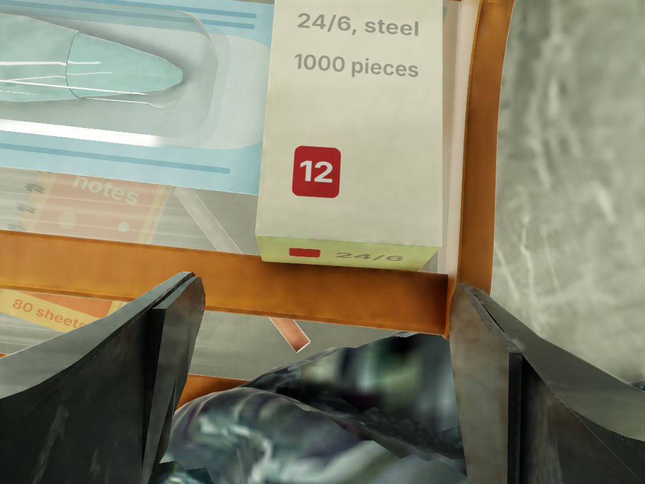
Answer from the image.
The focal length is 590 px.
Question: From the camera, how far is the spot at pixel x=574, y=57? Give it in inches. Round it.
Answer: 15 inches

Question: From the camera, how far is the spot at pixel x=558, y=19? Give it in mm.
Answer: 392 millimeters

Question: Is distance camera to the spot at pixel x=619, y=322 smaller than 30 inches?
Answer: yep

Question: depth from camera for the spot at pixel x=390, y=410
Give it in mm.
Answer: 276 millimeters

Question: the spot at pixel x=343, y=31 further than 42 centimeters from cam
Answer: nope

